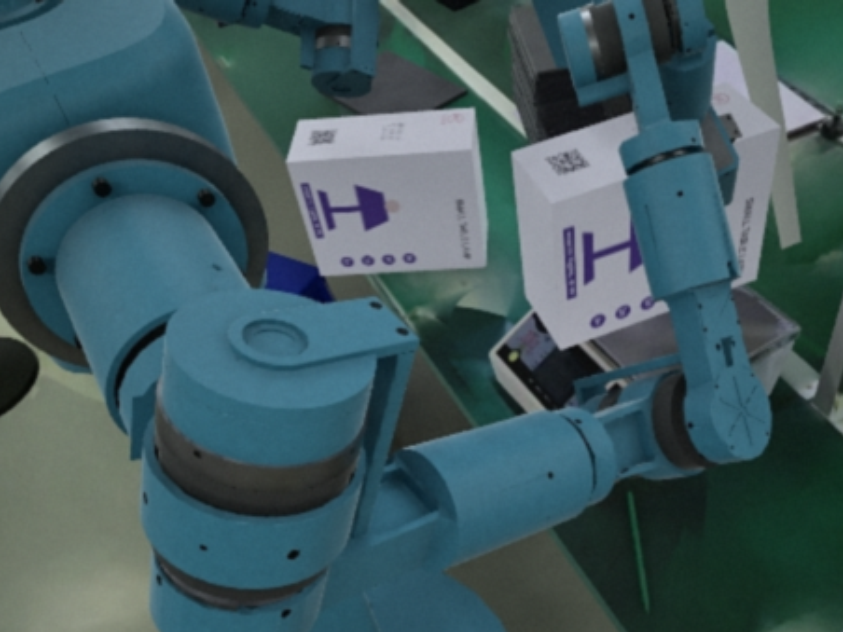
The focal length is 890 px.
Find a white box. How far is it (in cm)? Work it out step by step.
Position in the image: (388, 166)
Edge pixels: (298, 200), (482, 187)
Size in pixels = sqrt((482 - 298)^2 + (200 - 187)^2) = 184 px
Actual size: about 27.9 cm
Depth = focal length * actual size / size in pixels = 890 * 27.9 / 184 = 135.0 cm
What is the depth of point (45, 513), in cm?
217.2
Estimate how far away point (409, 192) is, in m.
1.323
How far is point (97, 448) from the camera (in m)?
2.292
